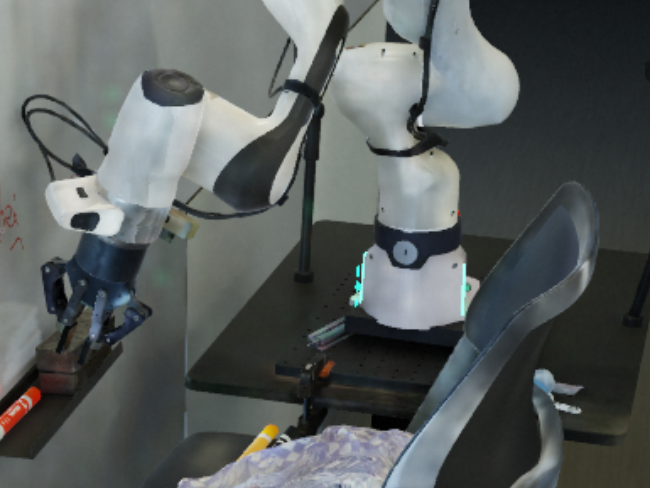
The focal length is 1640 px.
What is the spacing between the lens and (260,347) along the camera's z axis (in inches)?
93.27

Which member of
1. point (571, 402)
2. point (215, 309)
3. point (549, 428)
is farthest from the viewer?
point (215, 309)

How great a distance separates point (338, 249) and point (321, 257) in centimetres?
5.3

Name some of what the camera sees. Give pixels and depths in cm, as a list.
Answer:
- whiteboard eraser (75, 384): 192.9 cm
- red marker (26, 406): 188.3 cm

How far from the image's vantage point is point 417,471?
1.599 metres

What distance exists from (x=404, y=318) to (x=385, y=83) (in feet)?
1.093

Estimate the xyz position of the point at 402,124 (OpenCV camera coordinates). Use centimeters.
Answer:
(10.5, -16.2, 222.3)

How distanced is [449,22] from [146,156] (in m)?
0.573

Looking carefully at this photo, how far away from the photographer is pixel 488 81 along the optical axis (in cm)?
218.6

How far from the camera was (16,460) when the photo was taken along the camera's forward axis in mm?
1953

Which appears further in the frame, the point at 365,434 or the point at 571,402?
the point at 571,402

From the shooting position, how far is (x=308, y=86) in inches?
70.82

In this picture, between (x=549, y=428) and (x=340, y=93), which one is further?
(x=340, y=93)

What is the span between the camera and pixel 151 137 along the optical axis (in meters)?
1.703

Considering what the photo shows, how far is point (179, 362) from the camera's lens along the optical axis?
8.674 feet

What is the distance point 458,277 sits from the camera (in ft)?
7.564

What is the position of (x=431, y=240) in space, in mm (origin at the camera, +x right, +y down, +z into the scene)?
(146, -5, 2266)

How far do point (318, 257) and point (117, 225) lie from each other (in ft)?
3.343
